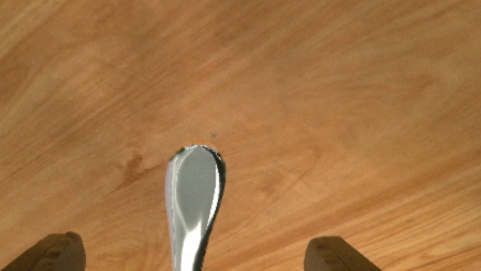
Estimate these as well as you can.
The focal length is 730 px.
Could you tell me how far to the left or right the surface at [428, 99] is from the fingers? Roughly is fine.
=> Best guess: 8 cm right.
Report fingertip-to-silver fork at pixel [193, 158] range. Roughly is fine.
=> Around 6 cm to the silver fork at pixel [193, 158].
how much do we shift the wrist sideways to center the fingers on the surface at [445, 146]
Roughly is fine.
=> About 9 cm right.
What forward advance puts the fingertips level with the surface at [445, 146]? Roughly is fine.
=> 9 cm in the pointing direction.
